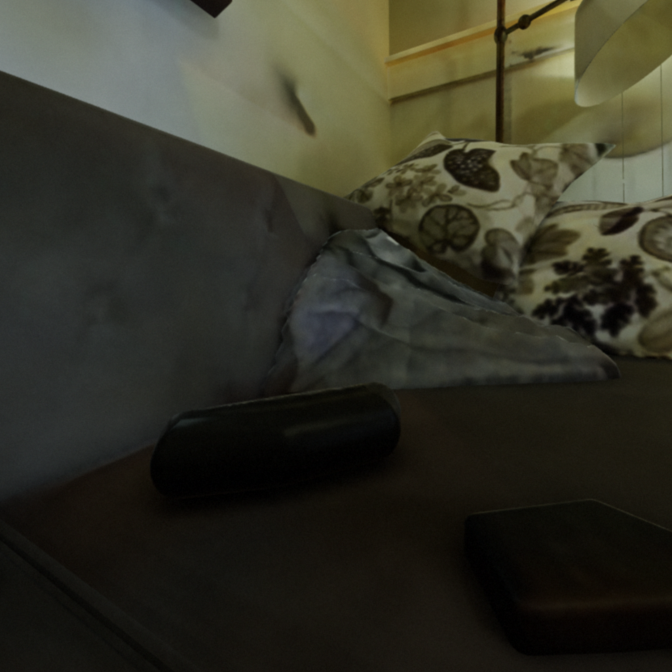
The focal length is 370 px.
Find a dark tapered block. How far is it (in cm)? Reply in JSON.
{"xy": [532, 589], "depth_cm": 11.3}
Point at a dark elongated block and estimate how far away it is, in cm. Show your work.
Location: (301, 450)
Edges: (150, 461), (400, 422)
Size in the image = sqrt((400 - 150)^2 + (461 - 422)^2) = 253 px
Physical size ≈ 12.9 cm
Distance from the camera = focal length * physical size / size in the image = 370 * 12.9 / 253 = 18.9 cm
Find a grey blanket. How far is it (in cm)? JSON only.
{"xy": [412, 339], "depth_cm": 43.8}
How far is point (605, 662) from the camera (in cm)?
10.5
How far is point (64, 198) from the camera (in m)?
0.300
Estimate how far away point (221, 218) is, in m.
0.439
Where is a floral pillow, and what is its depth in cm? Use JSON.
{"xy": [622, 261], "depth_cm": 57.6}
